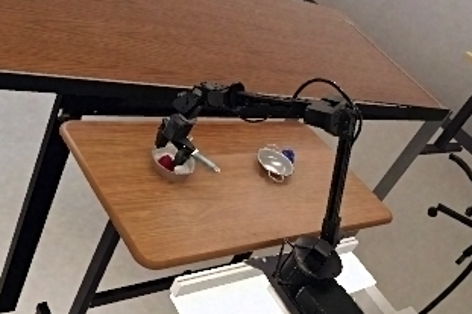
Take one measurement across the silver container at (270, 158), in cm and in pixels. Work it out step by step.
Actual span ≈ 8.7 cm
Edges: (261, 148), (285, 175)
Span in pixels = sqrt((285 - 261)^2 + (175 - 148)^2) = 36 px
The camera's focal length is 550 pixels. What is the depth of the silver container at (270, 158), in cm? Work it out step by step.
Depth = focal length * actual span / span in pixels = 550 * 8.7 / 36 = 132.9 cm
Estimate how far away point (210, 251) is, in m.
1.03
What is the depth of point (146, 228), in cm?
100.1
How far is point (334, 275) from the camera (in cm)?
101.6
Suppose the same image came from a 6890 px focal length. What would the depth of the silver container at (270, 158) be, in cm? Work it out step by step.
Depth = focal length * actual span / span in pixels = 6890 * 8.7 / 36 = 1665.1 cm
